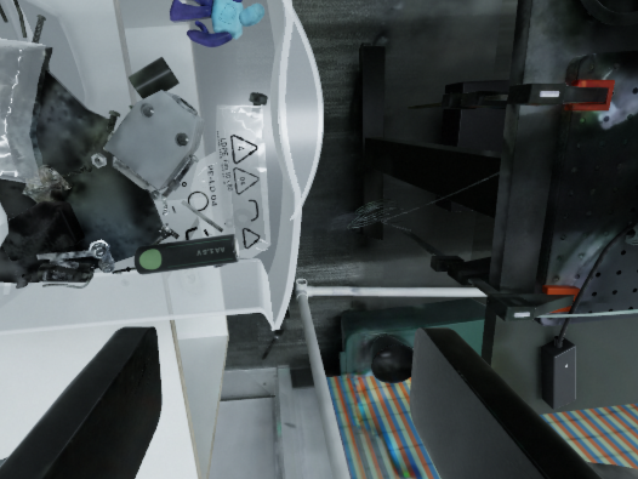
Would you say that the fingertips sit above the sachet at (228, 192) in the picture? No.
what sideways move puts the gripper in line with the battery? It's 1.3 inches to the left.
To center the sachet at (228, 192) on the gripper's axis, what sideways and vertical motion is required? You'd move 1.0 inches to the left and 0.9 inches up.
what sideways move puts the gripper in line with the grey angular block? It's 1.9 inches to the left.
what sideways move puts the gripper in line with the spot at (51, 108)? It's 4.0 inches to the left.
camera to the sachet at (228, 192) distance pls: Roughly 5.9 inches.
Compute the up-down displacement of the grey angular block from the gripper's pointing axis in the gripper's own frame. 2.1 inches up in the wrist view.
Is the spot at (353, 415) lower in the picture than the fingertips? Yes.
